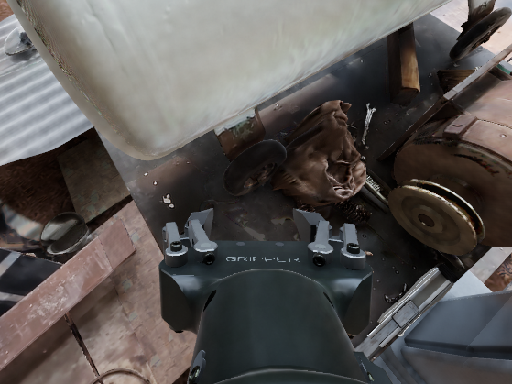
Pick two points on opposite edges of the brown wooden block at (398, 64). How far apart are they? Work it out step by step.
Actual size: about 5.5 cm
Edge pixels: (388, 66), (417, 63)
Apparent size = sqrt((417 - 388)^2 + (66 - 63)^2) = 29 px
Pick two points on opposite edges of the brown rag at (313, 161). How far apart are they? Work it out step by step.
Actual size: about 13.4 cm
Edge pixels: (303, 119), (325, 205)
Apparent size = sqrt((325 - 303)^2 + (205 - 119)^2) = 89 px
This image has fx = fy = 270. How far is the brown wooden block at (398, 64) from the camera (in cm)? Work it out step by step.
Distance = focal length * actual size / apparent size = 270 * 5.5 / 29 = 51.2 cm
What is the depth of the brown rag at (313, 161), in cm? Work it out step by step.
Distance = focal length * actual size / apparent size = 270 * 13.4 / 89 = 40.7 cm
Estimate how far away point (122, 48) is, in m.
0.189
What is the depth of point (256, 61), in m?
0.250
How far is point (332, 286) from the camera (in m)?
0.103
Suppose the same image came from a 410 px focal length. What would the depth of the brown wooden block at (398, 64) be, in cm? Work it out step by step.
Distance = focal length * actual size / apparent size = 410 * 5.5 / 29 = 77.8 cm
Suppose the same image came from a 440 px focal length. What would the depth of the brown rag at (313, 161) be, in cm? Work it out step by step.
Distance = focal length * actual size / apparent size = 440 * 13.4 / 89 = 66.2 cm
